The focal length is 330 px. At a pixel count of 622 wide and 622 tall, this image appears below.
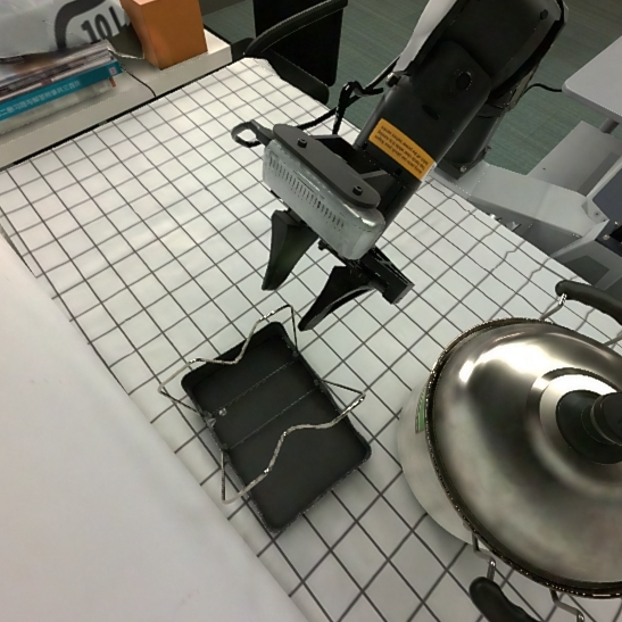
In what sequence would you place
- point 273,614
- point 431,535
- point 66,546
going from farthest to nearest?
point 431,535, point 273,614, point 66,546

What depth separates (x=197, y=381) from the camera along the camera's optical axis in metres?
0.405

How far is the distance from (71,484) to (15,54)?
76.6 centimetres

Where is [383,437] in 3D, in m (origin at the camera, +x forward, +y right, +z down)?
(0.391, 0.088, 0.154)

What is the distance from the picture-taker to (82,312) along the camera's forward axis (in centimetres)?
45.1

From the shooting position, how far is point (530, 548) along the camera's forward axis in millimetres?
223

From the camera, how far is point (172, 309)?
0.458 meters

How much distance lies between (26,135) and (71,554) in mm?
771

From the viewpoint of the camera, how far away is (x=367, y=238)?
17.1cm

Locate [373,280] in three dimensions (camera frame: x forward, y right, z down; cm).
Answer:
(25.3, 4.8, -2.3)

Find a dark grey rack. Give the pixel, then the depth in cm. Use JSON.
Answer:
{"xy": [314, 453], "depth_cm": 37.5}

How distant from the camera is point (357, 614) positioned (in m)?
0.308

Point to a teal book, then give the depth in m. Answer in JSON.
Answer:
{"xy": [8, 106], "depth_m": 0.574}

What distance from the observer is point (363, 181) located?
0.186 m

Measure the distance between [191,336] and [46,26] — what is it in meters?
0.593

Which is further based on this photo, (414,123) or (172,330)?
(172,330)

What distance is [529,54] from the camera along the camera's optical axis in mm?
190

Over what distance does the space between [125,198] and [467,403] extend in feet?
1.907

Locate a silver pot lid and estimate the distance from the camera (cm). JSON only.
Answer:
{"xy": [574, 492], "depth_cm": 22.3}

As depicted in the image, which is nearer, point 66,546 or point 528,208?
point 66,546
